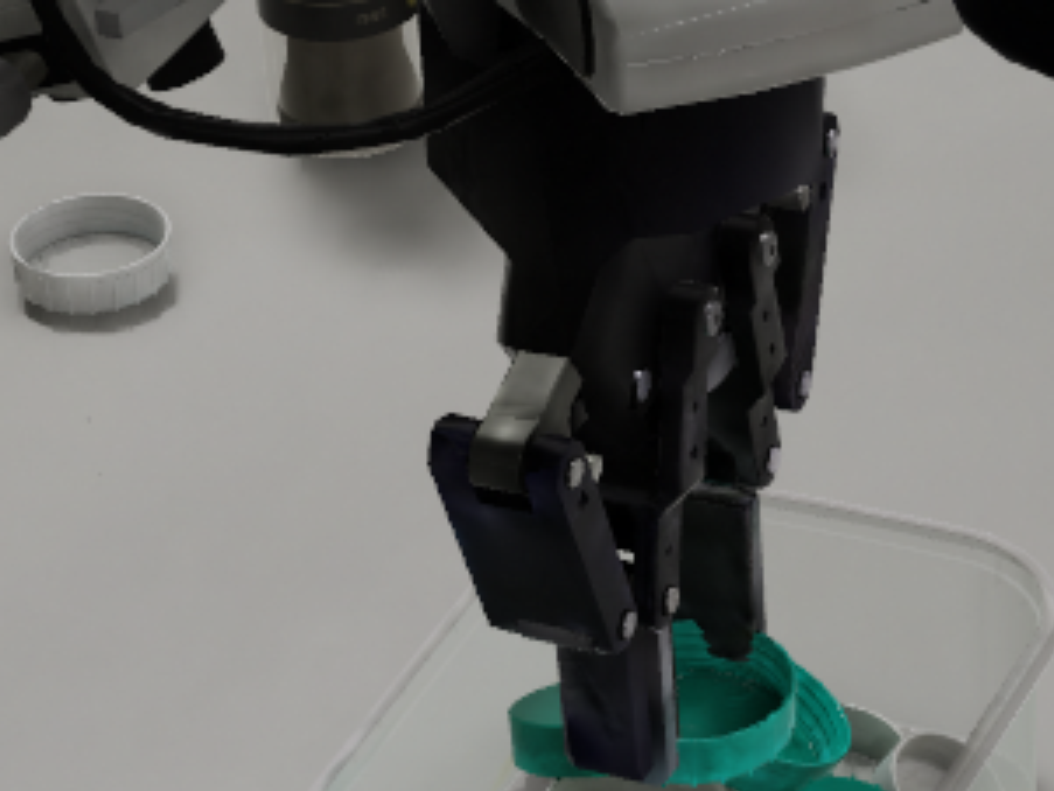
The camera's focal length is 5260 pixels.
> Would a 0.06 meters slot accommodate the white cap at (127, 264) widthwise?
Yep.
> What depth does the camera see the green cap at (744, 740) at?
1.008 meters.
